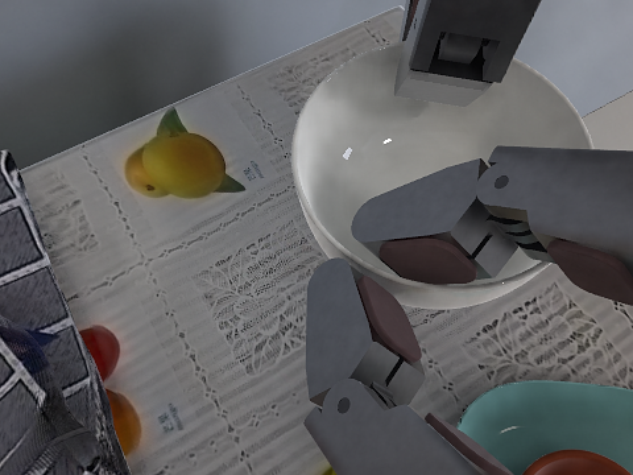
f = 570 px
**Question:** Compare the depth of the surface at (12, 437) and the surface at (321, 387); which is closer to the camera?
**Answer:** surface at (321, 387)

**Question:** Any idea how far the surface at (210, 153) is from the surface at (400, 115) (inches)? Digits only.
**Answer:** 6.9

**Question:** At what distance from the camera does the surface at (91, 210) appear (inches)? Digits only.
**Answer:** 15.8

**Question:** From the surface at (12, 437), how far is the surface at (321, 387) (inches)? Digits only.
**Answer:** 7.6

